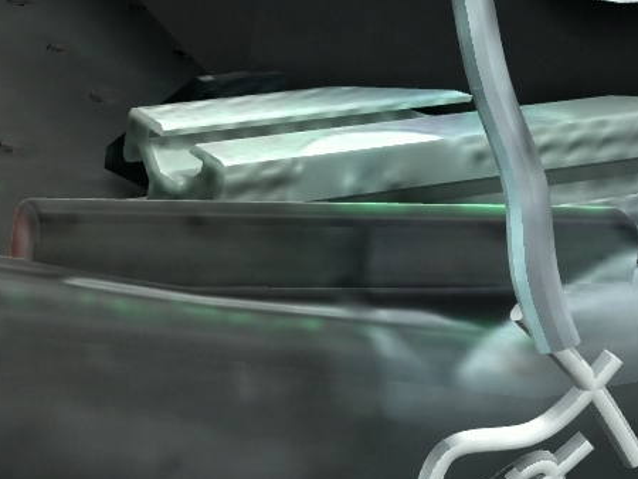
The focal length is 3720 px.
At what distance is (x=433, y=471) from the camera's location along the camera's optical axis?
0.479 m

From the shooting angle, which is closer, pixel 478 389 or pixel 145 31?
pixel 478 389

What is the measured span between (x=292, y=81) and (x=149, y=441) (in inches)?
4.85

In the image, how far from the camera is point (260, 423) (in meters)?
0.521

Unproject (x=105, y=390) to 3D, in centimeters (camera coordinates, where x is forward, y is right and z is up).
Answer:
(50.6, -2.9, -2.1)

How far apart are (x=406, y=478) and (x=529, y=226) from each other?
0.260 ft

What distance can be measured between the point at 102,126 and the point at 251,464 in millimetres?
154

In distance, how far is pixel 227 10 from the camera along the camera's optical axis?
2.054ft

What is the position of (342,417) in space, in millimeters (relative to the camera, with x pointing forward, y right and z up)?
(525, 3, -25)

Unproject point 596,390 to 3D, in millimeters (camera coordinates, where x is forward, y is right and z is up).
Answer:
(483, 36, -20)

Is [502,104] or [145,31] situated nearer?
[502,104]

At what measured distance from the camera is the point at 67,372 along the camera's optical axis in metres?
0.502

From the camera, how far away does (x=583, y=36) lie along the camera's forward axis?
0.638m

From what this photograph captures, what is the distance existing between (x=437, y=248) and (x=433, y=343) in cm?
2.2

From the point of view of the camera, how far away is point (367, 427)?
1.729 ft

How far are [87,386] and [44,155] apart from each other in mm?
147

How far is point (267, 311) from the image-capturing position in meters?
0.535

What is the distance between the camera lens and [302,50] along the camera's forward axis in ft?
2.034

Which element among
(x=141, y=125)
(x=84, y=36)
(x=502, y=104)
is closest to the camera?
(x=502, y=104)

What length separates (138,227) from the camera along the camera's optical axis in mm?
535

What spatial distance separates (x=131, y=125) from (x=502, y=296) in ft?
0.250

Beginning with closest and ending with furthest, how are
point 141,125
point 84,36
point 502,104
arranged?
1. point 502,104
2. point 141,125
3. point 84,36
